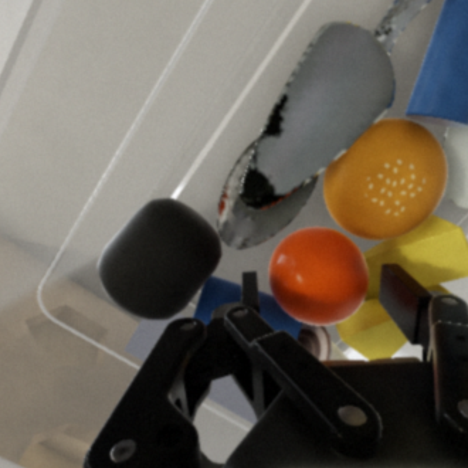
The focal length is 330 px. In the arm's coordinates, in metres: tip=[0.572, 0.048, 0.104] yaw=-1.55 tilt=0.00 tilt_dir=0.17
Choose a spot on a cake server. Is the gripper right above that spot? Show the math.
Cake server: pixel (308, 115)
Where the gripper would land: (307, 262)
Error right in the picture ≈ -0.002 m
Error up in the picture ≈ 0.079 m
Picture right, in the arm's axes = (cos(yaw), sin(yaw)) = (cos(-1.55), sin(-1.55)) = (0.021, -1.000)
Picture up, in the arm's axes = (-sin(yaw), cos(yaw)) = (1.000, 0.021)
Move = error right · picture right + error up · picture up = -0.002 · (0.021, -1.000) + 0.079 · (1.000, 0.021) = (0.079, 0.004) m
New position = tip + move = (0.572, 0.048) + (0.079, 0.004) = (0.651, 0.052) m
Length of the move = √(0.079² + 0.004²) = 0.079 m
Lined up (within 0.02 m)? 0.079 ≥ 0.02, so no
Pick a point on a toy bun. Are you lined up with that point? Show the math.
Toy bun: pixel (396, 197)
Where the gripper would land: (307, 262)
Error right in the picture ≈ 0.041 m
Error up in the picture ≈ 0.039 m
Picture right, in the arm's axes = (cos(yaw), sin(yaw)) = (cos(-1.55), sin(-1.55)) = (0.021, -1.000)
Picture up, in the arm's axes = (-sin(yaw), cos(yaw)) = (1.000, 0.021)
Move = error right · picture right + error up · picture up = 0.041 · (0.021, -1.000) + 0.039 · (1.000, 0.021) = (0.040, -0.040) m
New position = tip + move = (0.572, 0.048) + (0.040, -0.040) = (0.612, 0.008) m
Length of the move = √(0.040² + (-0.040)²) = 0.057 m
Lined up (within 0.02 m)? 0.057 ≥ 0.02, so no
